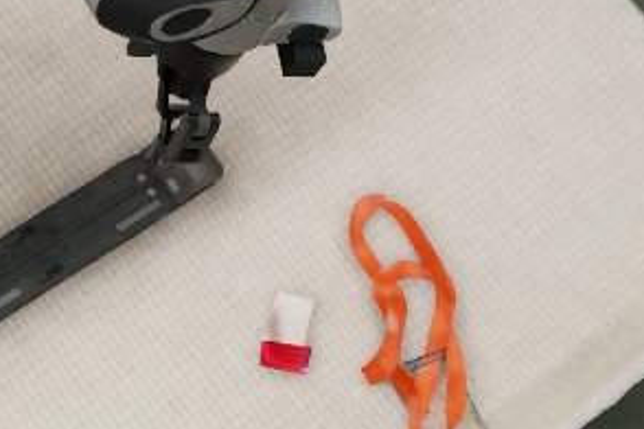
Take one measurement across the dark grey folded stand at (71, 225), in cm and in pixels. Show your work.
Actual size: about 6.4 cm
Opposite edges: (56, 201), (95, 262)
Size in the image = sqrt((95 - 56)^2 + (262 - 201)^2) = 72 px
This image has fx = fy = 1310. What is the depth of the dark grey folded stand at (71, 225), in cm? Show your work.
Depth = focal length * actual size / size in the image = 1310 * 6.4 / 72 = 116.4 cm
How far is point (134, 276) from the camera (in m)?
1.175
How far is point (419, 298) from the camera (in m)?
1.208
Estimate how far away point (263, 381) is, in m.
1.177
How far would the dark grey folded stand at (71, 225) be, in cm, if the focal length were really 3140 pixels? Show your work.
Depth = focal length * actual size / size in the image = 3140 * 6.4 / 72 = 279.1 cm
